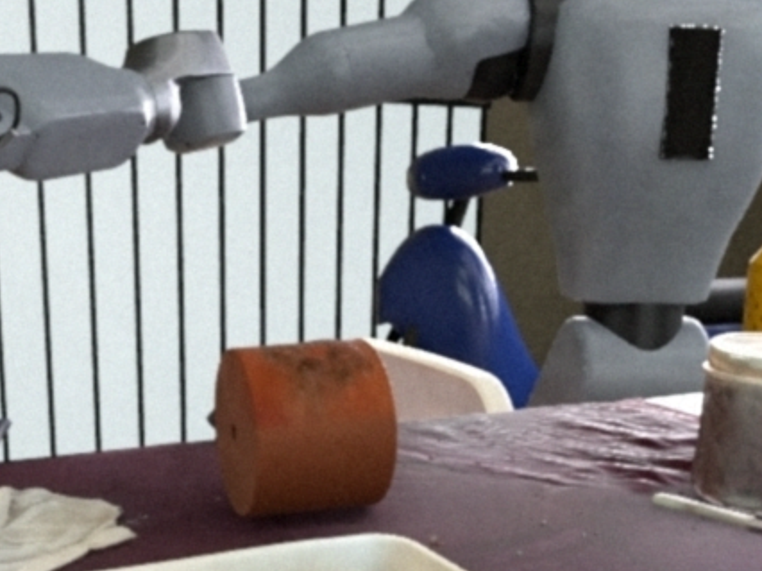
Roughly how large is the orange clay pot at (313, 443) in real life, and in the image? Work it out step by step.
True size ≈ 11.3 cm
Opposite edges: (298, 342), (312, 509)
Apparent size = sqrt((312 - 298)^2 + (509 - 342)^2) = 168 px
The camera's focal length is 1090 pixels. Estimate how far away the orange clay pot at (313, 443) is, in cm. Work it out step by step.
Distance = focal length * true size / apparent size = 1090 * 11.3 / 168 = 73.3 cm
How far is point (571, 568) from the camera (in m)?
0.668
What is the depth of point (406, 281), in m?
2.350
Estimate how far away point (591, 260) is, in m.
1.285
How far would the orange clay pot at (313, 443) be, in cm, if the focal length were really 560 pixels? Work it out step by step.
Distance = focal length * true size / apparent size = 560 * 11.3 / 168 = 37.7 cm
